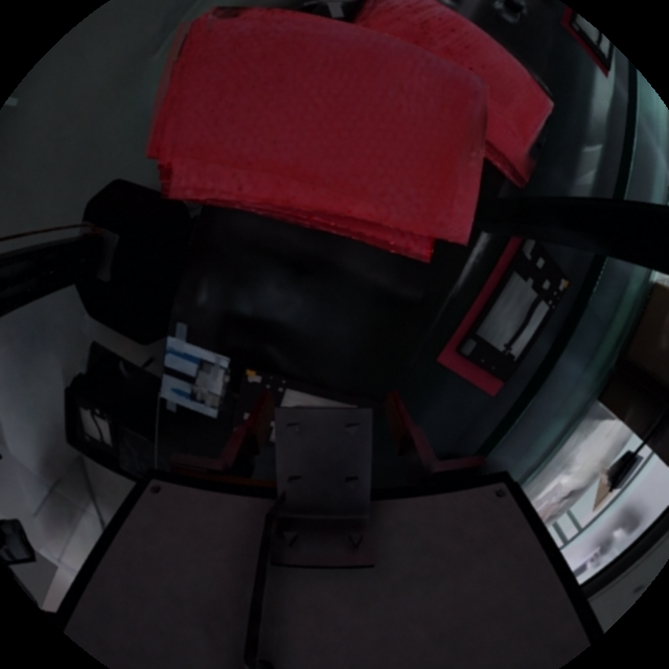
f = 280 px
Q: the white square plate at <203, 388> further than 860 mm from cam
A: no
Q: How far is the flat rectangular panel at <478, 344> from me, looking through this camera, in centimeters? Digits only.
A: 43.1
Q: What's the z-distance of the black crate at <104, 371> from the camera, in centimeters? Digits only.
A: 68.1
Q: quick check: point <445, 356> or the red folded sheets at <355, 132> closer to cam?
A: red folded sheets at <355, 132>
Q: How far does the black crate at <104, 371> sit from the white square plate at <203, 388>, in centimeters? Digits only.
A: 58.6
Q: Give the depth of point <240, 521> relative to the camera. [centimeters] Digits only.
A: 6.8
